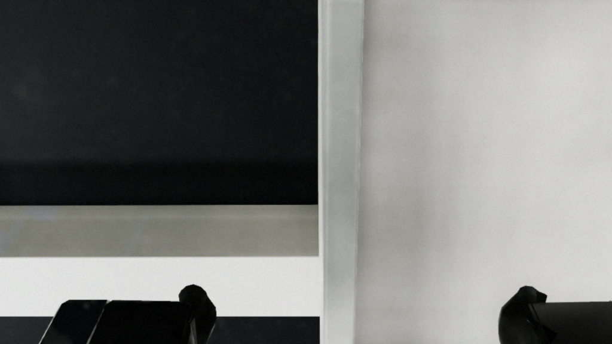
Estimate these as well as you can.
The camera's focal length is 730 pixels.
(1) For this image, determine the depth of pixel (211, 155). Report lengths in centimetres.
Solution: 21.4 centimetres
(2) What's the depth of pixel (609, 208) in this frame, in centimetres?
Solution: 11.1 centimetres
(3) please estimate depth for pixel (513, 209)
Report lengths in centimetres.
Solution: 11.1 centimetres
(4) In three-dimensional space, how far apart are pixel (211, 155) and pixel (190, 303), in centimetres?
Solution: 13.8 centimetres
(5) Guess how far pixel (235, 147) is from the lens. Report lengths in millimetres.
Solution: 213 millimetres
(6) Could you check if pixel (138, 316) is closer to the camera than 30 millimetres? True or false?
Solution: false
